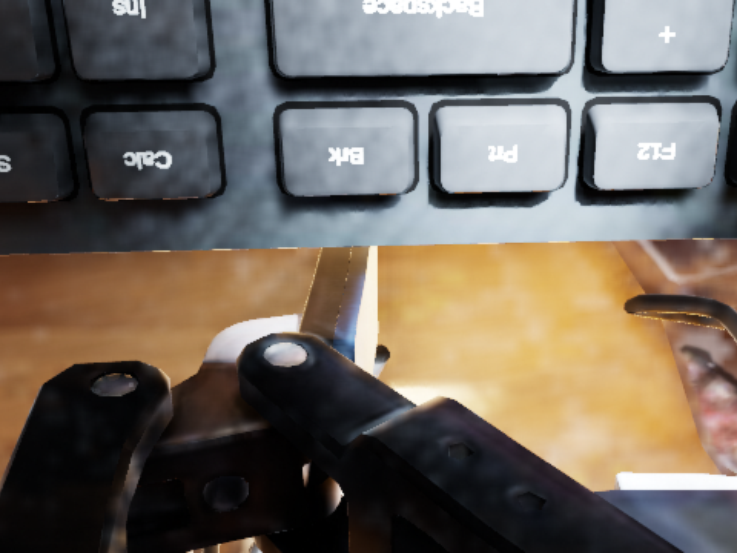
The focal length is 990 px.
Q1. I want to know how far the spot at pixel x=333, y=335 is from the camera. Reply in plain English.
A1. I'd estimate 12.3 centimetres.

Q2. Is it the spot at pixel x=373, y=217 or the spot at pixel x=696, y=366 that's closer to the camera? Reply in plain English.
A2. The spot at pixel x=373, y=217, it seems.

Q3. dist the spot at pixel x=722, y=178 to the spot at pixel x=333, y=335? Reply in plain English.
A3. Somewhere around 5.4 centimetres.

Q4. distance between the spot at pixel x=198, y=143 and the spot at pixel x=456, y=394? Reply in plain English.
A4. Estimated: 8.6 centimetres.

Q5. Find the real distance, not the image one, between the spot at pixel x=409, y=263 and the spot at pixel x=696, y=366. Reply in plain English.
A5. I'd say 5.9 centimetres.

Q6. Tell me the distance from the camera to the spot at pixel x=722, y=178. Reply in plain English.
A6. Roughly 12.6 centimetres.

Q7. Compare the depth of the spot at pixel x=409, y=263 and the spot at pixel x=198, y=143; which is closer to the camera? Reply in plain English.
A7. The spot at pixel x=198, y=143 is in front.

